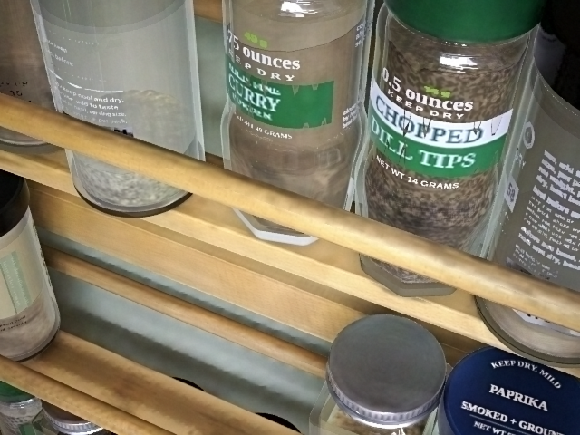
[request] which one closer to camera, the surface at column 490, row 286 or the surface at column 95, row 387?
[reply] The surface at column 490, row 286.
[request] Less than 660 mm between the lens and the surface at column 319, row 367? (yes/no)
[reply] Yes.
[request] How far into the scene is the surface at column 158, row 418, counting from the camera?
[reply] 424 mm.
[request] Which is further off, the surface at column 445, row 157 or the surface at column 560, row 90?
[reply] The surface at column 445, row 157.
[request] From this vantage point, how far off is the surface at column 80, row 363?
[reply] 444 mm.
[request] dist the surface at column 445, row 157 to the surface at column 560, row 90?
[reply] 39 mm.
